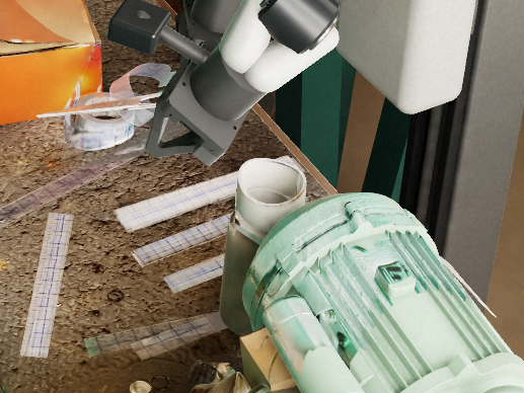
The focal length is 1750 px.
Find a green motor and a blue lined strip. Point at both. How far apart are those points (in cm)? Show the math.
Green motor: pixel (376, 278), depth: about 163.8 cm
Blue lined strip: pixel (40, 319), depth: about 183.9 cm
Offset in the image plane: about 35.1 cm
Depth offset = 183.9 - 163.8 = 20.1 cm
Total distance = sqrt(offset in the image plane^2 + depth offset^2) = sqrt(35.1^2 + 20.1^2) = 40.4 cm
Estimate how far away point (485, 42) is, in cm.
214.5
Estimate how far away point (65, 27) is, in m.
2.066
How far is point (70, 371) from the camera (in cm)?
179.1
